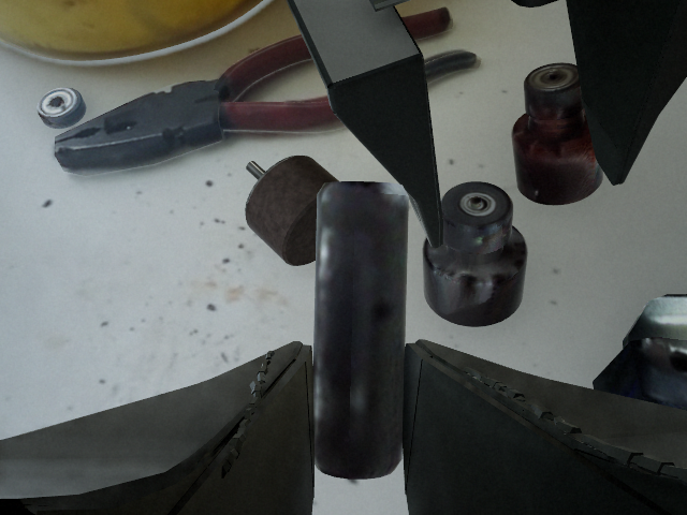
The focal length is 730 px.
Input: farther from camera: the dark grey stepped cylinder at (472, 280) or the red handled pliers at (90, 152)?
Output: the red handled pliers
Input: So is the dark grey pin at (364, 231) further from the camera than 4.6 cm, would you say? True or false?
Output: true
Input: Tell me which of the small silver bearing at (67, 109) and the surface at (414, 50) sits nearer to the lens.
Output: the surface at (414, 50)
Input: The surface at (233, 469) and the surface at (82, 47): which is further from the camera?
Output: the surface at (82, 47)
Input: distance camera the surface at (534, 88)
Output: approximately 26.9 cm
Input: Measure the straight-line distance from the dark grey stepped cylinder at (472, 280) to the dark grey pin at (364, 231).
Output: approximately 16.4 cm
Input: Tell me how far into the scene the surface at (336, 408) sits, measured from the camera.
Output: approximately 9.2 cm
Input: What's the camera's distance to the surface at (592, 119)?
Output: approximately 21.9 cm
